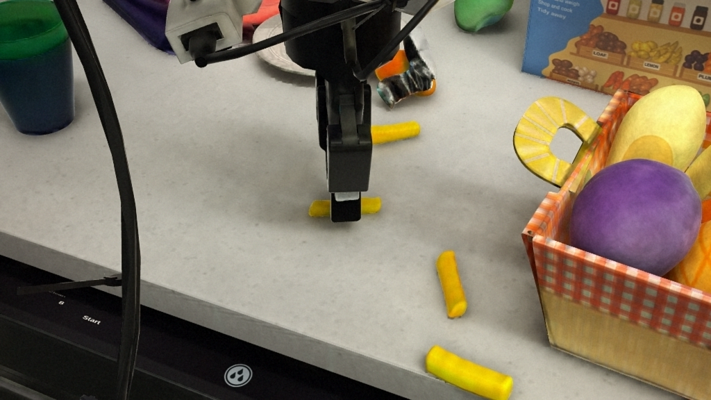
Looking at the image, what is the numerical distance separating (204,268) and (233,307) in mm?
46

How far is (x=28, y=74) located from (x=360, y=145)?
319 mm

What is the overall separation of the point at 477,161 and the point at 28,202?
0.357 meters

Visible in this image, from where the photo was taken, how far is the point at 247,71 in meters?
0.793

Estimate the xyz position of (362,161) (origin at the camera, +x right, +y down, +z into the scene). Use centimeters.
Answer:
(0.5, -2.4, 51.3)

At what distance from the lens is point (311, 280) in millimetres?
564

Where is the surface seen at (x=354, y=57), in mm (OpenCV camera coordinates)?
(-1, -76, 439)

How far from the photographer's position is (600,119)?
53.7cm

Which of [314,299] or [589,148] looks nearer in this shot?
[589,148]

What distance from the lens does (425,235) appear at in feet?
1.968

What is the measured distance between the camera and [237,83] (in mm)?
776

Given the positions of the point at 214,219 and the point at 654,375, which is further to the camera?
the point at 214,219

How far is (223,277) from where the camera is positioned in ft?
1.863

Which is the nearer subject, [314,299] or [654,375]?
[654,375]

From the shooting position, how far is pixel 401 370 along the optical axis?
50.4 centimetres

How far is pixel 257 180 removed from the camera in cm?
65.5

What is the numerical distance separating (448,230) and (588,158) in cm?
13.2

